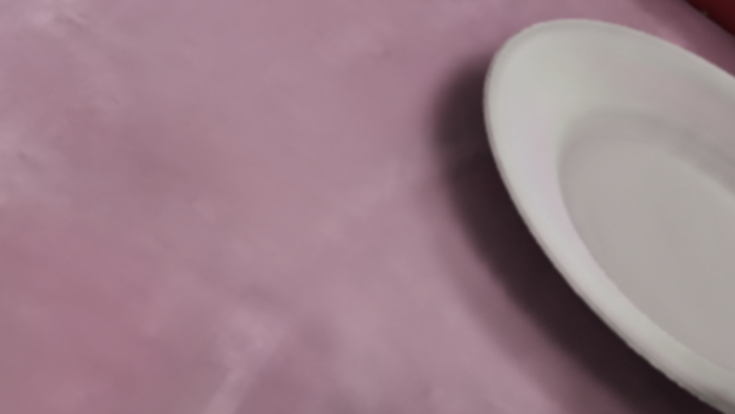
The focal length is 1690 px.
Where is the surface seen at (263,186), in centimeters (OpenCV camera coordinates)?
(-2.8, -0.6, 46.4)

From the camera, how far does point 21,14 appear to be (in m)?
0.463

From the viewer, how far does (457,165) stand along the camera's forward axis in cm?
51.8

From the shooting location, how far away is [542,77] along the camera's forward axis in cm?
54.5

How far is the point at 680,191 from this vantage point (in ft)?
1.851

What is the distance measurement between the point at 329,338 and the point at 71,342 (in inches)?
2.88

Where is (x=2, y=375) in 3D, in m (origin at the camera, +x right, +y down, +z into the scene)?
(-0.080, 0.037, 0.375)

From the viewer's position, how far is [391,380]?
437 millimetres

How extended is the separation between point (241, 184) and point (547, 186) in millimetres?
101

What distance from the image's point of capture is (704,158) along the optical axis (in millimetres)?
584

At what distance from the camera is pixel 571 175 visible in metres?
0.537

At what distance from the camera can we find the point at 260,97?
1.612 feet

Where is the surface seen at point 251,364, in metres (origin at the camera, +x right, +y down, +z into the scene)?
(-0.028, 0.038, 0.415)

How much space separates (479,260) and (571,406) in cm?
5.2

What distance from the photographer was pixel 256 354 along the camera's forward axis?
41.9cm
